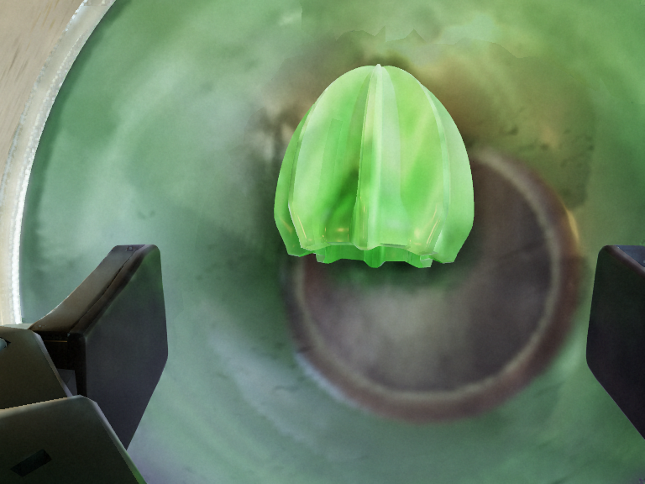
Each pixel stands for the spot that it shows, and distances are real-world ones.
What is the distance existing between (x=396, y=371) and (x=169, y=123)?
10.3cm

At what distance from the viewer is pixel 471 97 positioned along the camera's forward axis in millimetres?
226

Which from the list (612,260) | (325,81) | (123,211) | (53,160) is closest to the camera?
(612,260)

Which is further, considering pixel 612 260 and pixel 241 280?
pixel 241 280

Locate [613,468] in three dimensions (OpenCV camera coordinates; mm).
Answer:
(73, 57, 179)

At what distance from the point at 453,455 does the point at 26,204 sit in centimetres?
13.5

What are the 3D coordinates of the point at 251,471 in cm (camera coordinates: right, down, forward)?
(-2.0, 6.4, 19.8)

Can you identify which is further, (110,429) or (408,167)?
(408,167)

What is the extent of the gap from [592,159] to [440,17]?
0.206ft

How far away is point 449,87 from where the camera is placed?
0.228 m

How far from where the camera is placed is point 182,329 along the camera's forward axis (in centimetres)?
21.6

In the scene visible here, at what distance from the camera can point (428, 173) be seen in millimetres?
185

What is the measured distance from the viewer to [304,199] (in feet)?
0.615

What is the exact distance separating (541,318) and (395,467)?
0.205 ft

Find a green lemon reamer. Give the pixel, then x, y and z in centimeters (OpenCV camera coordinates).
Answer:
(382,182), at (1.6, -1.6, 19.1)

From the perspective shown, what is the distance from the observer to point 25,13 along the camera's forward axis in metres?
0.285

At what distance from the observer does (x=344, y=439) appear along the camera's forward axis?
0.213 meters

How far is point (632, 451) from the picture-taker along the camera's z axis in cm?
17.8
